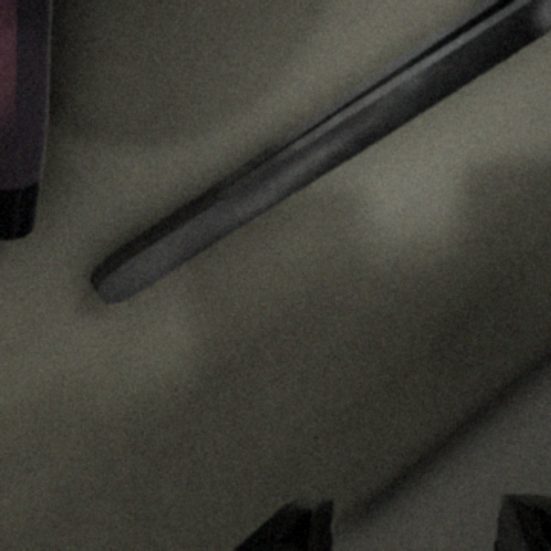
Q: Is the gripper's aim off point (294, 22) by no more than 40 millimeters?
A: Yes
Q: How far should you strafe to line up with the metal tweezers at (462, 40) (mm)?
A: Approximately 13 millimeters right.
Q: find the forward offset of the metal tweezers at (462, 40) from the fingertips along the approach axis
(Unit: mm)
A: 86 millimeters from the fingertips.
